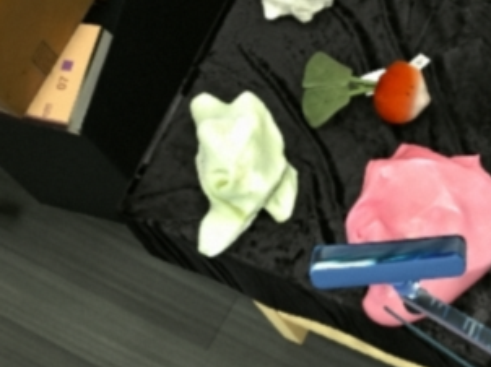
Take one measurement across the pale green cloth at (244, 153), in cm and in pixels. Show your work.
Actual size ≈ 19.2 cm
Opposite edges: (241, 94), (248, 225)
Size in pixels = sqrt((248 - 241)^2 + (225 - 94)^2) = 131 px
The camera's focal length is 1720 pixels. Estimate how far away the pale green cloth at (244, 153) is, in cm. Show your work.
Distance = focal length * actual size / size in pixels = 1720 * 19.2 / 131 = 252.1 cm
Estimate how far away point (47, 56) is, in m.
2.953
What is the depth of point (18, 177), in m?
3.400
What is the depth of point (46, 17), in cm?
290.1
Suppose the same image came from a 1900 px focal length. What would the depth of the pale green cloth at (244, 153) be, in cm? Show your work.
Distance = focal length * actual size / size in pixels = 1900 * 19.2 / 131 = 278.5 cm
